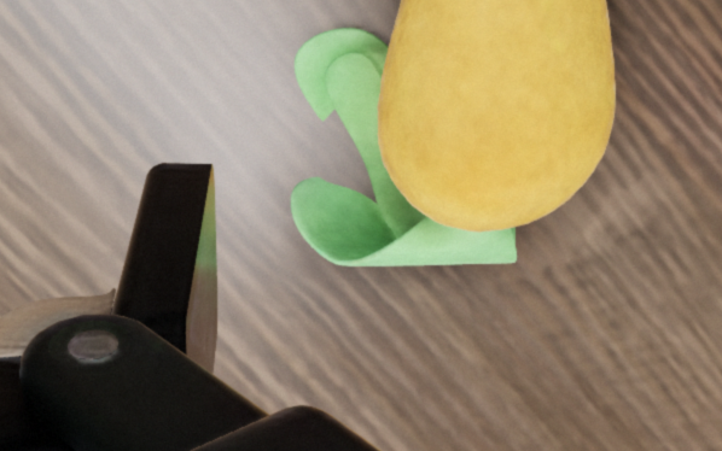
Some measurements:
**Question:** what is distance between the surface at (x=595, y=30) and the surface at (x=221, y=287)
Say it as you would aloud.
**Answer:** Ten centimetres.

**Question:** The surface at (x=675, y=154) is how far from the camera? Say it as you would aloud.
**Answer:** Twenty-seven centimetres.

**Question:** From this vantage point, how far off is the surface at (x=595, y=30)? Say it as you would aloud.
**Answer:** Twenty-three centimetres.

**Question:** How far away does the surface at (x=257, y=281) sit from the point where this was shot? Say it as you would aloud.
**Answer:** Twenty-nine centimetres.

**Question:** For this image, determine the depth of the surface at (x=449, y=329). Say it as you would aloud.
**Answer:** Twenty-nine centimetres.

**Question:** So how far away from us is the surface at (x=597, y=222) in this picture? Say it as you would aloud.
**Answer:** Twenty-eight centimetres.

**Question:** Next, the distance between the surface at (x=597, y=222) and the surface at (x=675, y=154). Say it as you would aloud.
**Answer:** Two centimetres.

